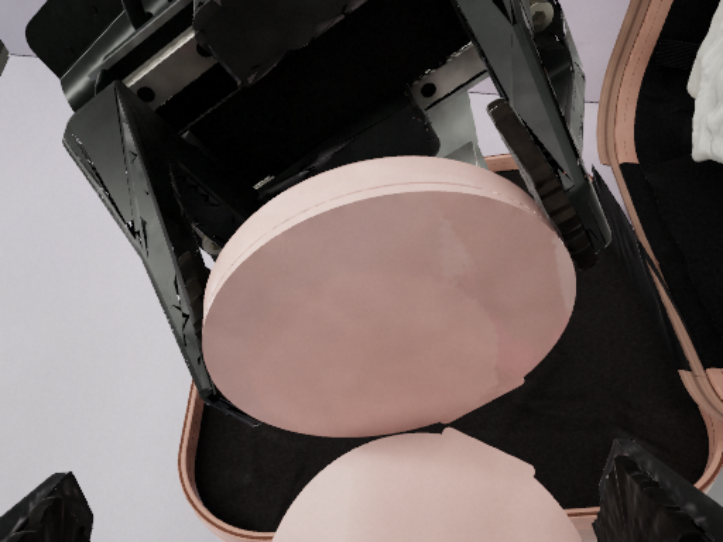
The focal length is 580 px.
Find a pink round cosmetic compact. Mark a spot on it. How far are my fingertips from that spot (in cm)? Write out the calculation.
Where the fingertips would meet: pixel (344, 478), depth ~ 10.1 cm
Pink round cosmetic compact: pixel (343, 338), depth ~ 8.8 cm
Forward = object depth - fingertip depth = 8.8 - 10.1 = -1.3 cm
Right of the fingertips ~ 0.0 cm
Down from the fingertips ~ -2.6 cm
Distance = sqrt(forward**2 + right**2 + down**2) = sqrt((-1.3)**2 + 0.0**2 + (-2.6)**2) = 2.9 cm
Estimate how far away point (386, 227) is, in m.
0.073
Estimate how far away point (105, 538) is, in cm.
59.8
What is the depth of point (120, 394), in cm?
65.9
